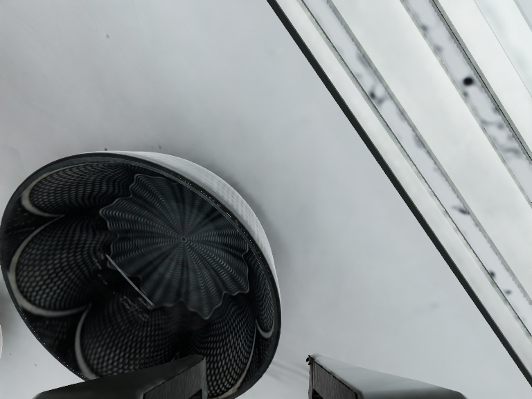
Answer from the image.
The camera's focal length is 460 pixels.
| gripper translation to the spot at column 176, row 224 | 3.9 cm to the left; 3.8 cm up; 6.7 cm forward |
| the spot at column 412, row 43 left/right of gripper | right |
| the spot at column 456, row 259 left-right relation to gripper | right |
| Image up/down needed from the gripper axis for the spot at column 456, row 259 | up |
